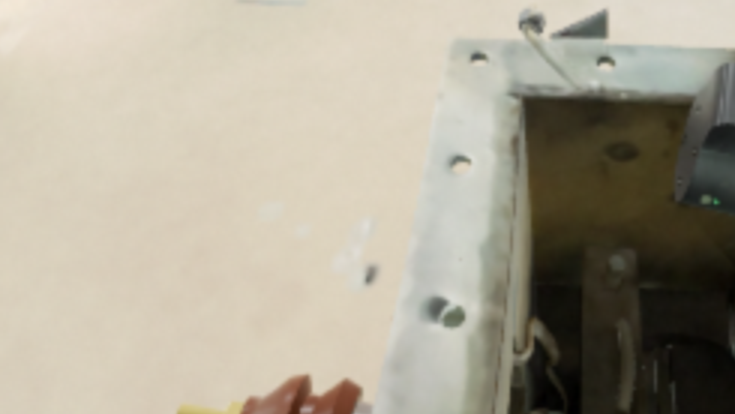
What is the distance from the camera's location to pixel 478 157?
0.31 metres

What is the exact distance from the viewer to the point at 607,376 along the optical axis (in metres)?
0.38

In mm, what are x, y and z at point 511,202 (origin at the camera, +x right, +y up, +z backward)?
(74, 3, -293)

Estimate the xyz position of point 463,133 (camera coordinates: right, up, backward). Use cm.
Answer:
(5.5, 4.0, -32.1)

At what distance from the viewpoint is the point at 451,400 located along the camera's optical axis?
0.26m

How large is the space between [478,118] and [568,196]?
0.13 m

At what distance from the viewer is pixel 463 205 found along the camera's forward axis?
298 millimetres

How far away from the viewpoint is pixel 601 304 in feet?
1.33

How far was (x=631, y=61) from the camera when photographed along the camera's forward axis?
32.3cm

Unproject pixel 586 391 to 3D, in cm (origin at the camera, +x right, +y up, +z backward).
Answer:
(14.4, -11.7, -38.3)

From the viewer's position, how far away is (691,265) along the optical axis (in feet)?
1.51

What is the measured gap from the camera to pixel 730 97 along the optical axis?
0.23 meters

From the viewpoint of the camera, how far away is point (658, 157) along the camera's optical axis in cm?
34.9
